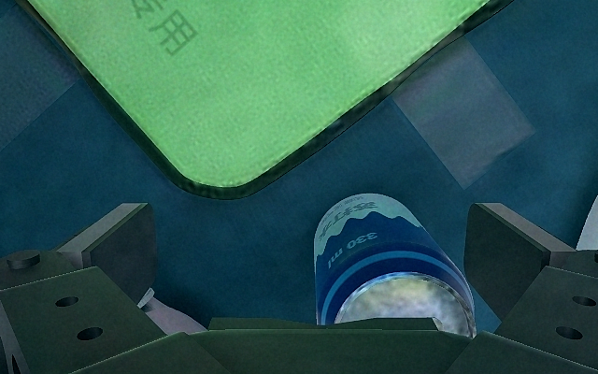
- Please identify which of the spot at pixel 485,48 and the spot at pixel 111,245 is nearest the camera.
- the spot at pixel 111,245
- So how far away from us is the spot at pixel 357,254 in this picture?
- 7.1 inches
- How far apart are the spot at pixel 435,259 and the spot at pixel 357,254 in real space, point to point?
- 1.2 inches
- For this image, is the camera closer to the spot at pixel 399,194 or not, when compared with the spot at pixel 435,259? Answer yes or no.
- no
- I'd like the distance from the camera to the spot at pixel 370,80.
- 10.2 inches
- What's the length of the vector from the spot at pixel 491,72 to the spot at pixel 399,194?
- 3.5 inches
